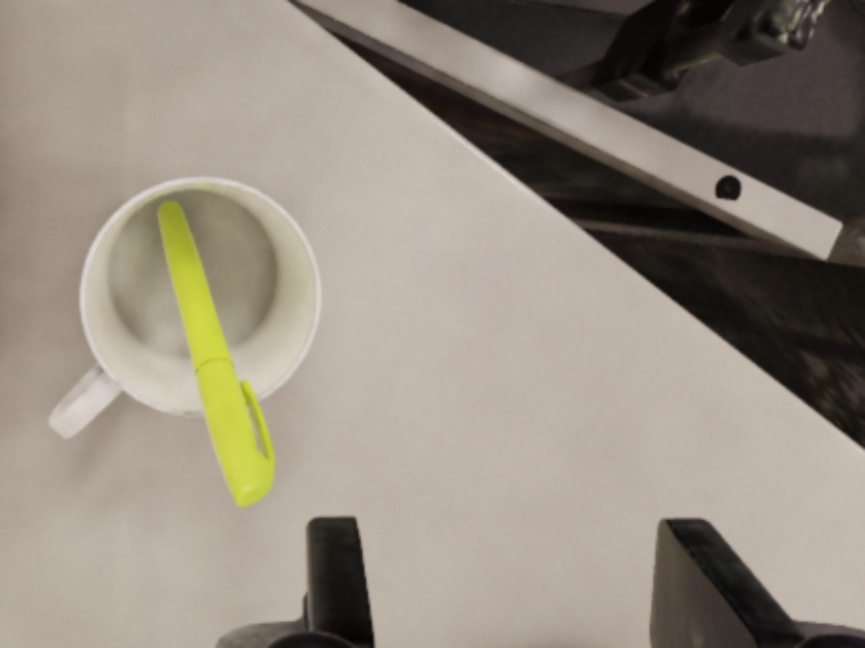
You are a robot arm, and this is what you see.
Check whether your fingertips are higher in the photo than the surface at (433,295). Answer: No.
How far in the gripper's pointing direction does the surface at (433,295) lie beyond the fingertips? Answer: 267 millimeters.
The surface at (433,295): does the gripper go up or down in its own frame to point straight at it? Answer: Down.
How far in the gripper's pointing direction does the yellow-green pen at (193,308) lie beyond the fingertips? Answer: 197 millimeters.
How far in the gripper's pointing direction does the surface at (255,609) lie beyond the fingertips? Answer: 246 millimeters.
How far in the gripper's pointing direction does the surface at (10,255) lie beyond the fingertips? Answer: 248 millimeters.
